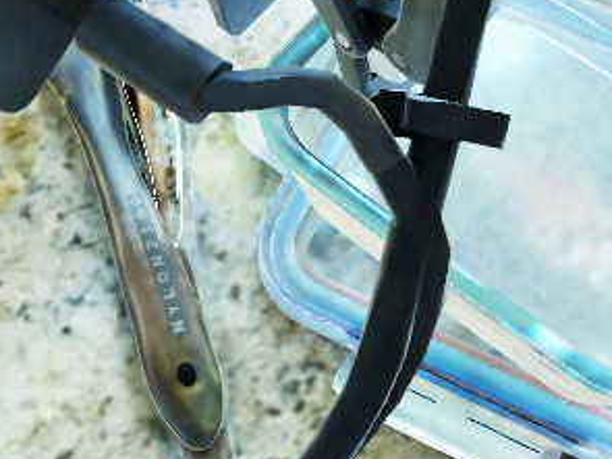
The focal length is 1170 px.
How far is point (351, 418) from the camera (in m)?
0.135
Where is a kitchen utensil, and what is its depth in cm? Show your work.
Location: (175, 314)
Edge pixels: (112, 253), (170, 234)
Size in pixels = sqrt((170 - 112)**2 + (253 - 234)**2) = 61 px
Physical size ~ 2.0 cm
Depth = focal length * physical size / size in pixels = 1170 * 2.0 / 61 = 38.4 cm
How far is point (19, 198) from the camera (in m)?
0.426
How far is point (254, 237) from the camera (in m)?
0.419
